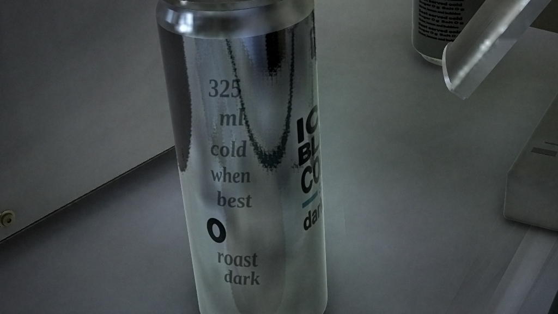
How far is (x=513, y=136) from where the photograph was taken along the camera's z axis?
490 mm

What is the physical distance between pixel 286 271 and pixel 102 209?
160 millimetres

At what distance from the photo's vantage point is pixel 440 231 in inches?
16.28

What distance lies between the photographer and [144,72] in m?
0.441

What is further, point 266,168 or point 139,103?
point 139,103

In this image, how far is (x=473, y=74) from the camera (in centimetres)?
27.7

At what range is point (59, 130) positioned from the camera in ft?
1.348

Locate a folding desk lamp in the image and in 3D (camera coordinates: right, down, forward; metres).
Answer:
(473,53), at (0.065, -0.035, 0.277)

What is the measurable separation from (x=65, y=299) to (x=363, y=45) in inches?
12.66

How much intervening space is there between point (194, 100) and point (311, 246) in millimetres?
82

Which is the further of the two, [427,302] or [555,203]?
[555,203]

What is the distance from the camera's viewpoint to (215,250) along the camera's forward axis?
0.323 m

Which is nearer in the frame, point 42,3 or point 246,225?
point 246,225

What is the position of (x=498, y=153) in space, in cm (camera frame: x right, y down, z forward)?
(12.6, -0.2, 47.4)

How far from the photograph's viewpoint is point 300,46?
0.941ft

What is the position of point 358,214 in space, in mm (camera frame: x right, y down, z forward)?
(41, 30, 431)

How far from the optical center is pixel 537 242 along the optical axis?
0.401 metres

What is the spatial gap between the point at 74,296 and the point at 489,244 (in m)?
0.201
